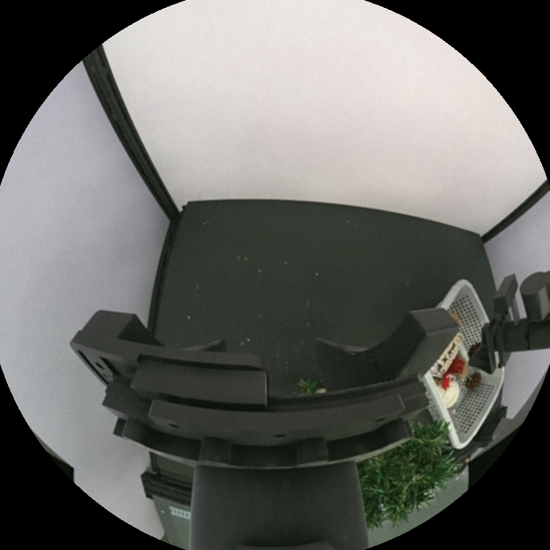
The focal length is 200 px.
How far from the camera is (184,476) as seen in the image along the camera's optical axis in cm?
25.3

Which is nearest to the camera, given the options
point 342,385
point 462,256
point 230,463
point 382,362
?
point 230,463

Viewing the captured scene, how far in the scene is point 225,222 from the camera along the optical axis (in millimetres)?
467

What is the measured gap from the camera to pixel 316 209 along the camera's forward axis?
0.489m

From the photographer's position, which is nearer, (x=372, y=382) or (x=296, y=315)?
(x=372, y=382)

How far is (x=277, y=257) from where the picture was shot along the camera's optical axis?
1.433 feet

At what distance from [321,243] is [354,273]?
0.348 feet

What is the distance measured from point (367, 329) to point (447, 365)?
0.937ft

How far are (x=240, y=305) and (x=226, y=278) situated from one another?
65 mm

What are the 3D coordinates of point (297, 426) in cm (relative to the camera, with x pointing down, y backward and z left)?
(2.5, -2.6, -0.4)

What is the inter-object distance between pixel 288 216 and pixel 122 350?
476 mm

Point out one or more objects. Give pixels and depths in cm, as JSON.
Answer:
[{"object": "cream wooden ornament", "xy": [454, 352], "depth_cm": 33.7}]

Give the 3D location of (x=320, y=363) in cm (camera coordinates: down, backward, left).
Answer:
(6.8, -14.0, -3.5)

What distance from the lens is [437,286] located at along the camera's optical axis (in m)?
0.424

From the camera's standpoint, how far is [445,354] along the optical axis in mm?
340

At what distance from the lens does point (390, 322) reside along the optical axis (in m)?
0.389

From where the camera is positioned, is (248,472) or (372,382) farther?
(372,382)

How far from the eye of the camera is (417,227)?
0.490 metres
